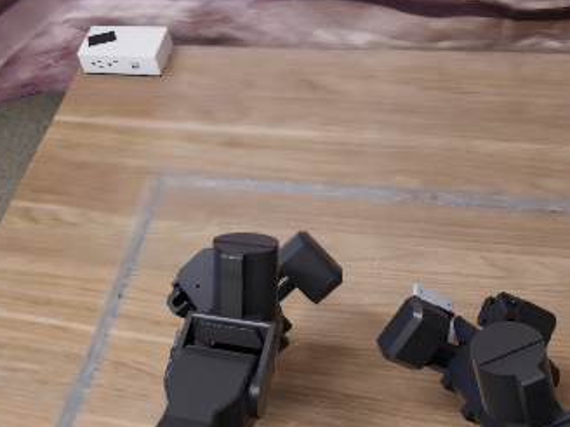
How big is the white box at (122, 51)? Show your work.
Physical size: about 15.3 cm
Edges: (78, 51), (172, 51)
Size in pixels = 172 - 78 = 94 px
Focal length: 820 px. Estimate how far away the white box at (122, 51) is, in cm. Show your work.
Depth = focal length * physical size / size in pixels = 820 * 15.3 / 94 = 133.5 cm
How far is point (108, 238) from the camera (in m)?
1.135
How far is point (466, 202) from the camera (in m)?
1.043
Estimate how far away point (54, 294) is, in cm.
109.4
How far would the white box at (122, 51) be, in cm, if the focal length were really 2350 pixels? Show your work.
Depth = focal length * physical size / size in pixels = 2350 * 15.3 / 94 = 382.5 cm
